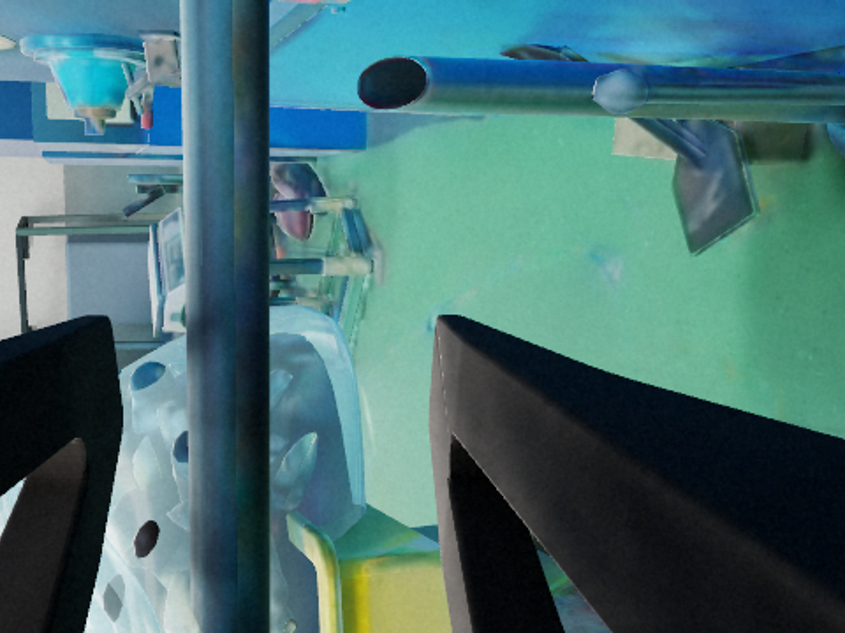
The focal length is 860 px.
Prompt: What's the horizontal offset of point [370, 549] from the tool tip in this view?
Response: Right 25 mm.

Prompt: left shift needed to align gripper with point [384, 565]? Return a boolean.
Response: False

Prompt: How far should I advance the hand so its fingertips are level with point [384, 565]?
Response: 168 mm.

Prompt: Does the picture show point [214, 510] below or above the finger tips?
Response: Below.

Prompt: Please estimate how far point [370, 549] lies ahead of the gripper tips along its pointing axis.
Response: 181 mm.

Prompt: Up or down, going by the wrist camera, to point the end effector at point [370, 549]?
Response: Down.

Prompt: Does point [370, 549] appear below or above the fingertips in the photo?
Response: Below.

